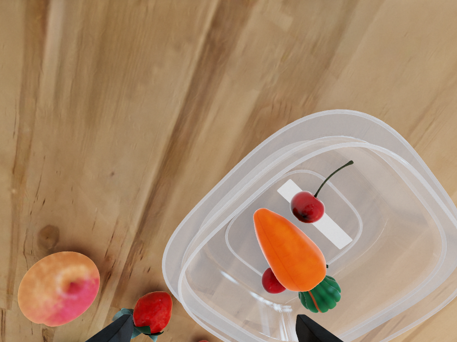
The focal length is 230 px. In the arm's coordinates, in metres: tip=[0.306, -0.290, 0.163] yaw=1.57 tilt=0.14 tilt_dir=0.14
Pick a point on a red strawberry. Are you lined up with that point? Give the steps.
Red strawberry: pixel (149, 309)
Going straight down, the gripper lands at: (212, 220)
Gap right in the picture ~ -0.053 m
Gap up in the picture ~ -0.073 m
Picture right, in the arm's axes = (cos(yaw), sin(yaw)) = (cos(1.57), sin(1.57)) = (0.001, 1.000)
Picture up, in the arm's axes = (-sin(yaw), cos(yaw)) = (-1.000, 0.001)
Move = gap right * picture right + gap up * picture up = -0.053 * (0.001, 1.000) + (-0.073) * (-1.000, 0.001) = (0.073, -0.053) m
Target = tip + move = (0.306, -0.290) + (0.073, -0.053) = (0.379, -0.343) m
Distance to move = sqrt(0.073**2 + (-0.053)**2) = 0.090 m
Lined up (within 0.02 m)? 0.090 >= 0.02, so no
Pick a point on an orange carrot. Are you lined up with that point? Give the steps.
Orange carrot: pixel (319, 295)
Going straight down, the gripper lands at: (212, 220)
Gap right in the picture ~ 0.081 m
Gap up in the picture ~ -0.045 m
Picture right, in the arm's axes = (cos(yaw), sin(yaw)) = (cos(1.57), sin(1.57)) = (0.001, 1.000)
Picture up, in the arm's axes = (-sin(yaw), cos(yaw)) = (-1.000, 0.001)
Move = gap right * picture right + gap up * picture up = 0.081 * (0.001, 1.000) + (-0.045) * (-1.000, 0.001) = (0.045, 0.081) m
Target = tip + move = (0.306, -0.290) + (0.045, 0.081) = (0.351, -0.209) m
Distance to move = sqrt(0.045**2 + 0.081**2) = 0.093 m
Lined up (within 0.02 m)? 0.093 >= 0.02, so no
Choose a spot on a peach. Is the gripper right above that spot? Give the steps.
Peach: pixel (47, 283)
Going straight down, the gripper lands at: (212, 220)
Gap right in the picture ~ -0.114 m
Gap up in the picture ~ -0.025 m
Picture right, in the arm's axes = (cos(yaw), sin(yaw)) = (cos(1.57), sin(1.57)) = (0.001, 1.000)
Picture up, in the arm's axes = (-sin(yaw), cos(yaw)) = (-1.000, 0.001)
Move = gap right * picture right + gap up * picture up = -0.114 * (0.001, 1.000) + (-0.025) * (-1.000, 0.001) = (0.025, -0.114) m
Target = tip + move = (0.306, -0.290) + (0.025, -0.114) = (0.331, -0.404) m
Distance to move = sqrt(0.025**2 + (-0.114)**2) = 0.117 m
Lined up (within 0.02 m)? 0.117 >= 0.02, so no
